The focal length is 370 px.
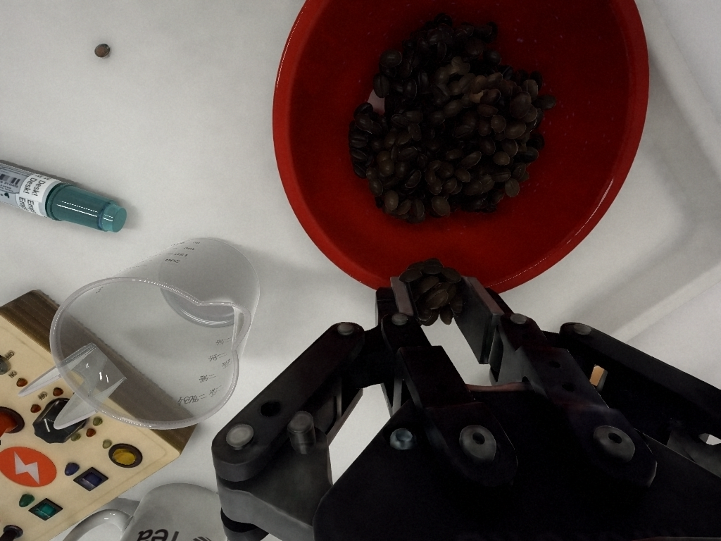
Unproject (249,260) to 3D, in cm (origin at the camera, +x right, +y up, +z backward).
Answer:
(-7.3, 0.7, -24.4)

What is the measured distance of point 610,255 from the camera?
0.248 m

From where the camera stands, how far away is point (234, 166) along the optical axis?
8.69 inches

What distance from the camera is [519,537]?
0.061 m

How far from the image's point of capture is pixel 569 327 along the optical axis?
122mm

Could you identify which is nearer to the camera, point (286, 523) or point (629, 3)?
point (286, 523)

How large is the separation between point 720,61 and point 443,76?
6.53 inches

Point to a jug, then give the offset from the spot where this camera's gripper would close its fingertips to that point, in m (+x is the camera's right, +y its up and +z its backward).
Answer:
(172, 325), offset (-0.155, -0.025, -0.074)

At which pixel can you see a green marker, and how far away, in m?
(58, 194), 0.206 m

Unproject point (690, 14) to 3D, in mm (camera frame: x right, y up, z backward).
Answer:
(178, 138, -200)

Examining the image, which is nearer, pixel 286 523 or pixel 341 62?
pixel 286 523

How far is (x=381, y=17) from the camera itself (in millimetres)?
176

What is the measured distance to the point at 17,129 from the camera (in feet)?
0.690

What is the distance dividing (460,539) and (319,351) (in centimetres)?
5.7

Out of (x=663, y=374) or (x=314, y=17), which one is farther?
(x=314, y=17)

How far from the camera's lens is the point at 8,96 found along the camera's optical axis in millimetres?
204

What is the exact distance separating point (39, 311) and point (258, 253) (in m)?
0.146

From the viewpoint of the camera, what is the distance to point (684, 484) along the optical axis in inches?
2.80

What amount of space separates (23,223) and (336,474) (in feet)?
0.965
